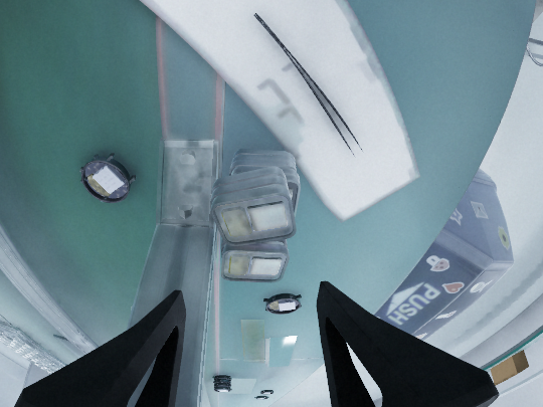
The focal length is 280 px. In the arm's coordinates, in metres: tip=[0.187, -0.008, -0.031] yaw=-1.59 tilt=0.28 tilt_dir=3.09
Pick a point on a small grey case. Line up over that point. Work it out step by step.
Small grey case: pixel (269, 214)
Going straight down, the gripper lands at: (249, 211)
Offset right in the picture ≈ 0.011 m
Offset up in the picture ≈ -0.003 m
Picture right, in the arm's axes = (cos(yaw), sin(yaw)) = (cos(-1.59), sin(-1.59)) = (-0.019, -1.000)
Picture up, in the arm's axes = (-sin(yaw), cos(yaw)) = (1.000, -0.019)
Move = offset right · picture right + offset up · picture up = 0.011 · (-0.019, -1.000) + (-0.003) · (1.000, -0.019) = (-0.003, -0.011) m
Goal = tip + move = (0.187, -0.008) + (-0.003, -0.011) = (0.184, -0.019) m
Distance to move = √((-0.003)² + (-0.011)²) = 0.011 m
Lined up to begin with (within 0.02 m)? 0.011 < 0.02, so yes
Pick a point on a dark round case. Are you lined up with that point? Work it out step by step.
Dark round case: pixel (109, 176)
Going straight down, the gripper lands at: (249, 211)
Offset right in the picture ≈ -0.107 m
Offset up in the picture ≈ -0.010 m, after correcting for the viewing angle (in raw pixels, the point is above the landing spot)
Picture right, in the arm's axes = (cos(yaw), sin(yaw)) = (cos(-1.59), sin(-1.59)) = (-0.019, -1.000)
Picture up, in the arm's axes = (-sin(yaw), cos(yaw)) = (1.000, -0.019)
Move = offset right · picture right + offset up · picture up = -0.107 · (-0.019, -1.000) + (-0.010) · (1.000, -0.019) = (-0.008, 0.107) m
Goal = tip + move = (0.187, -0.008) + (-0.008, 0.107) = (0.179, 0.099) m
Distance to move = √((-0.008)² + 0.107²) = 0.107 m
Lined up (within 0.02 m)? 0.107 ≥ 0.02, so no
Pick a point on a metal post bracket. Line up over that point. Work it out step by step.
Metal post bracket: pixel (186, 192)
Going straight down, the gripper lands at: (249, 211)
Offset right in the picture ≈ -0.043 m
Offset up in the picture ≈ -0.016 m, after correcting for the viewing angle (in raw pixels, the point is above the landing spot)
Picture right, in the arm's axes = (cos(yaw), sin(yaw)) = (cos(-1.59), sin(-1.59)) = (-0.019, -1.000)
Picture up, in the arm's axes = (-sin(yaw), cos(yaw)) = (1.000, -0.019)
Move = offset right · picture right + offset up · picture up = -0.043 · (-0.019, -1.000) + (-0.016) · (1.000, -0.019) = (-0.015, 0.043) m
Goal = tip + move = (0.187, -0.008) + (-0.015, 0.043) = (0.172, 0.035) m
Distance to move = √((-0.015)² + 0.043²) = 0.046 m
Lined up to begin with (within 0.02 m)? 0.046 ≥ 0.02, so no
